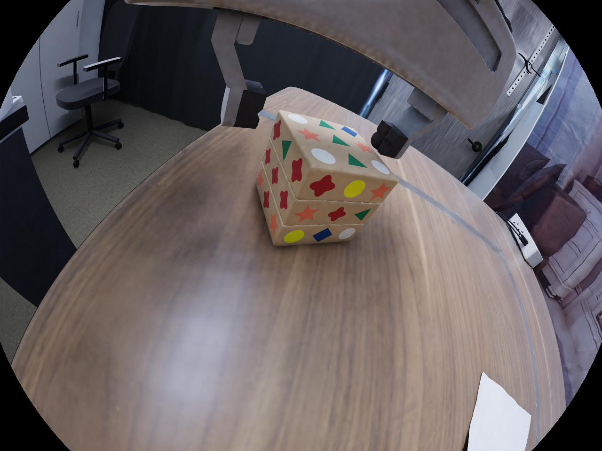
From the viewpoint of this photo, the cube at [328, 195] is 0.102 metres away.
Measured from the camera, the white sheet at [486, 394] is 0.094 metres away.
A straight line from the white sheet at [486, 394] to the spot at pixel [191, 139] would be 1.984 metres long.
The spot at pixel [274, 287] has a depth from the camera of 0.108 metres.
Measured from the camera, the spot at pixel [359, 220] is 0.130 metres away.
